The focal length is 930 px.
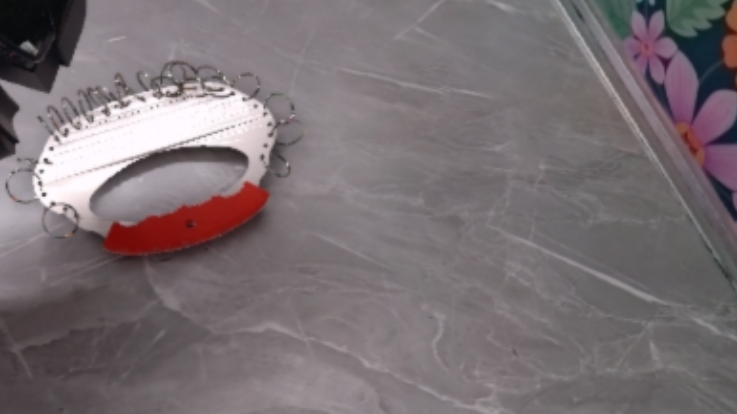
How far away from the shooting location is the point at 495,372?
1.992 feet

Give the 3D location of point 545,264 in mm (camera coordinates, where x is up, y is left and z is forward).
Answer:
(-40, -120, 659)

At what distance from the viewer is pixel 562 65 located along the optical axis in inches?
29.98

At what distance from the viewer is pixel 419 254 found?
0.642 meters

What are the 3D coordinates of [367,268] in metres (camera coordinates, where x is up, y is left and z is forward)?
(-0.041, 0.001, 0.628)

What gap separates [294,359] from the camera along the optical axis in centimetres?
58.2

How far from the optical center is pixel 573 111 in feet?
2.423

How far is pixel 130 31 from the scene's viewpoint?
2.273 ft

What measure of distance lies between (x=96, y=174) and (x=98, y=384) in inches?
5.90

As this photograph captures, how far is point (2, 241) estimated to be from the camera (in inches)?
22.86

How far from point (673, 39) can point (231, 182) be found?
393 mm

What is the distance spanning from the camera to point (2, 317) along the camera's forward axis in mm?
553

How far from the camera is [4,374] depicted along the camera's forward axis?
0.534 meters

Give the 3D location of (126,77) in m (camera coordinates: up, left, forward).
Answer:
(0.096, 0.177, 0.670)
